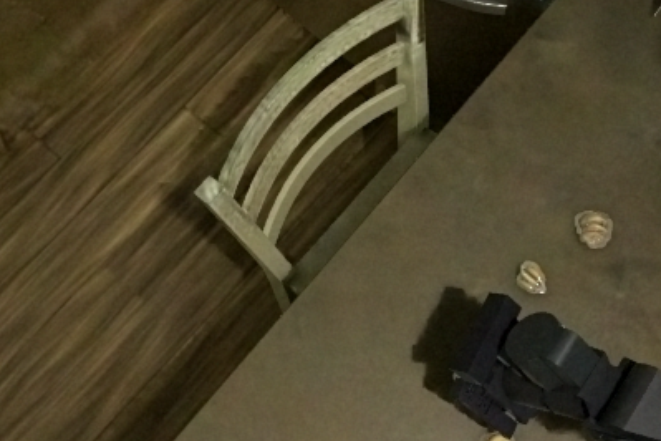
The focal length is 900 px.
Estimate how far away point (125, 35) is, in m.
2.49
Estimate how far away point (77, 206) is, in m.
2.32
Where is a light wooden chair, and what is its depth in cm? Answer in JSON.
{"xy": [252, 237], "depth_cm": 132.7}
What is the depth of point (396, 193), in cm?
120.2
